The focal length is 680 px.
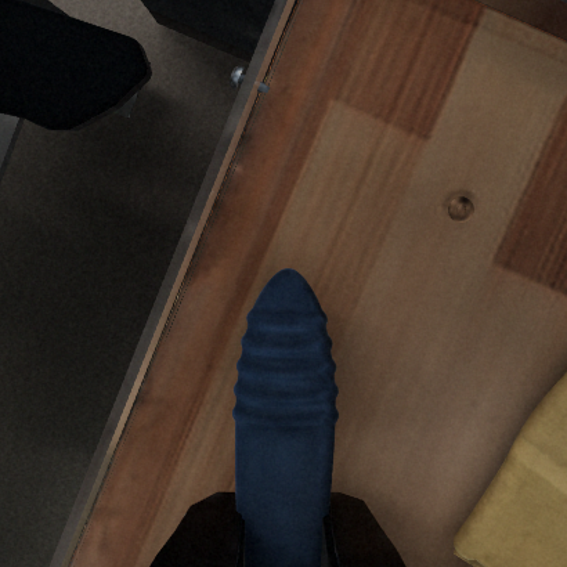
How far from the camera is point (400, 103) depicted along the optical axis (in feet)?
0.615

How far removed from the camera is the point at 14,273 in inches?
27.92

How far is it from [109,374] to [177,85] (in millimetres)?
310

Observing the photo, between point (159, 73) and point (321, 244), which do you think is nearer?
point (321, 244)

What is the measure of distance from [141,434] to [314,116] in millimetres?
104

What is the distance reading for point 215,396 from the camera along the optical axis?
0.659ft

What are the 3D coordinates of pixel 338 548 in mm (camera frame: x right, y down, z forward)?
(10, 51, 138)

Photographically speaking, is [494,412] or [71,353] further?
[71,353]

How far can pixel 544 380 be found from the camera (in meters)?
0.203

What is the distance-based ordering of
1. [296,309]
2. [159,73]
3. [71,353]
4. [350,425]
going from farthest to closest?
[71,353] > [159,73] > [350,425] > [296,309]

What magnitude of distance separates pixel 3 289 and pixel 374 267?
0.607 m

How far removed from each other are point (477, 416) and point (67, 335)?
0.591 m

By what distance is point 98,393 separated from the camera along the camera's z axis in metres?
0.734

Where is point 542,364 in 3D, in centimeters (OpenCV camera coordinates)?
(7.5, 2.3, 20.2)

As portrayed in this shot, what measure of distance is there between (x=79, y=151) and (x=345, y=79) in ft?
1.828

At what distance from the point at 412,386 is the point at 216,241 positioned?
0.231ft

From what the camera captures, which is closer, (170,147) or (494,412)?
(494,412)

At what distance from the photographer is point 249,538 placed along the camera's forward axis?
15.5 centimetres

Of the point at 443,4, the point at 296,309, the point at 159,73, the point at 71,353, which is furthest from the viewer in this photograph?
the point at 71,353

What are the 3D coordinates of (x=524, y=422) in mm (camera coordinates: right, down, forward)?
(70, 40, 205)

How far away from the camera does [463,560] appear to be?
212mm

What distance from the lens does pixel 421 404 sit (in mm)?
203

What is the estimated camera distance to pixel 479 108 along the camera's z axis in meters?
0.188
